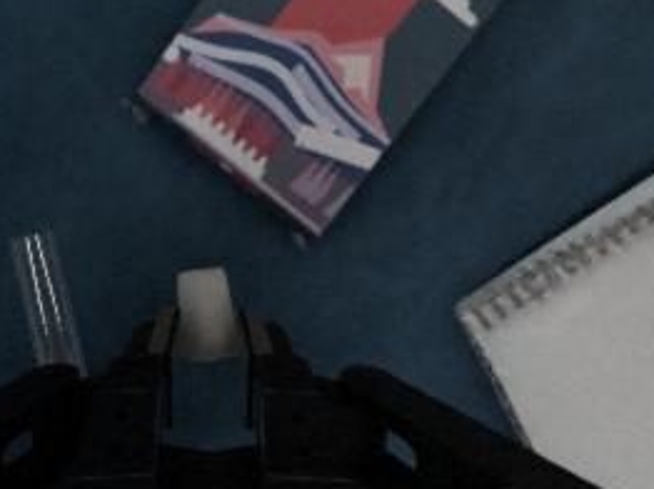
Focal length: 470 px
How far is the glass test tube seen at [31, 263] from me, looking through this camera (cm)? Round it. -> 17 centimetres.
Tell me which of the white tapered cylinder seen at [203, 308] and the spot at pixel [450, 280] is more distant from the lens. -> The spot at pixel [450, 280].
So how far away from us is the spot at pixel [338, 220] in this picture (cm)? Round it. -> 22 centimetres.
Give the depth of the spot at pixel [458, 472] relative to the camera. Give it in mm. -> 90 millimetres.
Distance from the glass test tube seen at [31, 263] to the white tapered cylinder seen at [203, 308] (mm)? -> 91 millimetres.
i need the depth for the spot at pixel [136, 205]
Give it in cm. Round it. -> 20 centimetres.
